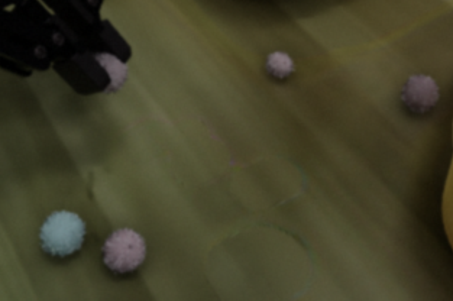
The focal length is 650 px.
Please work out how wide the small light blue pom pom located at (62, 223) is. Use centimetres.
1.8 cm.
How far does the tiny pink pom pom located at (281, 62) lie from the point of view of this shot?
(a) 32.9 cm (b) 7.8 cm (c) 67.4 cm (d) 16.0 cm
(a) 32.9 cm
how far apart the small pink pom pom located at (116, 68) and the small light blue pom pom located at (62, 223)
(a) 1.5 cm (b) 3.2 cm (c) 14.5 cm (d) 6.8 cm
(d) 6.8 cm
